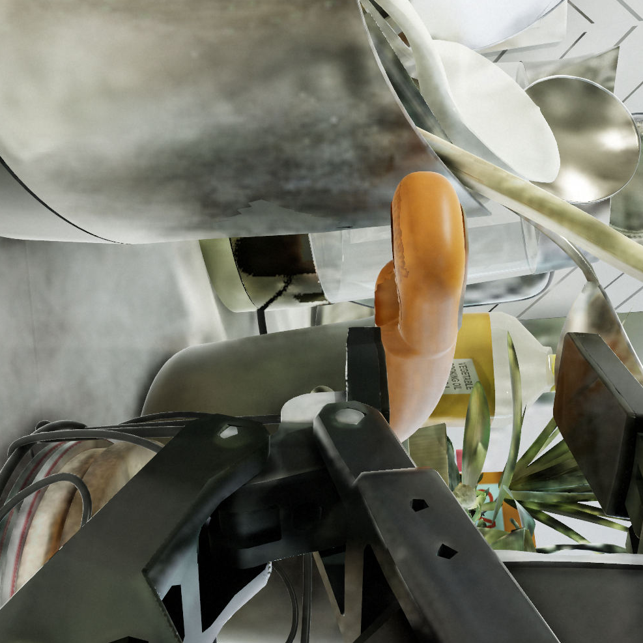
Tell me the distance from the viewpoint to the wire basket located at (159, 430). Tell me briefly. Answer: Close to 9 in.
Tell me how far into the scene the surface at (262, 146) sits, measured from the camera. Answer in a sentence. Answer: It's about 7 in away.
If you measured from the camera, would the potted plant located at (544, 491) or the surface at (580, 298) be closer? Tell me briefly. Answer: Going with the surface at (580, 298).
